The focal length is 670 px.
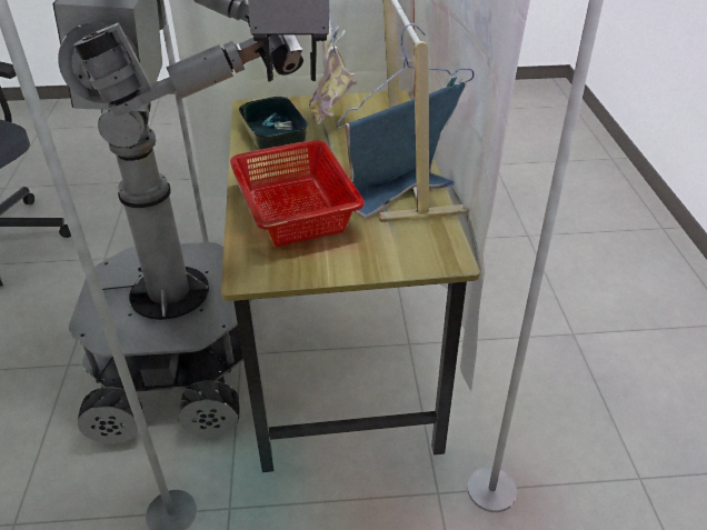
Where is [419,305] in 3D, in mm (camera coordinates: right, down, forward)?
(253, 153, 2570)

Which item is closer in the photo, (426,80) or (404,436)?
(426,80)

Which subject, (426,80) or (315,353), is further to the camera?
(315,353)

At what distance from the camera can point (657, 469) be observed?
200.0 centimetres

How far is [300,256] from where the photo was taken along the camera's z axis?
5.314 feet

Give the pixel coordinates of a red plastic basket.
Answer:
(326,180)

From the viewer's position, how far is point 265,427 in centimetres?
187.1

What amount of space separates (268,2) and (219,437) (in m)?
1.39

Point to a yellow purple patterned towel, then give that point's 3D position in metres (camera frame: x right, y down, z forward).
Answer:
[322, 96], at (-0.083, -0.456, 1.813)

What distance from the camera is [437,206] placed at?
1.78 metres

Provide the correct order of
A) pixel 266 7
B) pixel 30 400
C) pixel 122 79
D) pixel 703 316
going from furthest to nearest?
pixel 703 316 → pixel 30 400 → pixel 122 79 → pixel 266 7

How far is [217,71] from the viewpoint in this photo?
1306 mm

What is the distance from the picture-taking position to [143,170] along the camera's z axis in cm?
182.7

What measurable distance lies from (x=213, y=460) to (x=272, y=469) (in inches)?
7.44

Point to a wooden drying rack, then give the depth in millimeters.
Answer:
[392, 63], 1912 millimeters

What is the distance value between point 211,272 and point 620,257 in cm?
167.3

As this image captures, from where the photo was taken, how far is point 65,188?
1.21m

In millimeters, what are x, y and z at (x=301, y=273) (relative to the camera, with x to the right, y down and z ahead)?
(-121, 21, 1568)

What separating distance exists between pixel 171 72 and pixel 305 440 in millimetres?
1234

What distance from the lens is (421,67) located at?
1476 millimetres
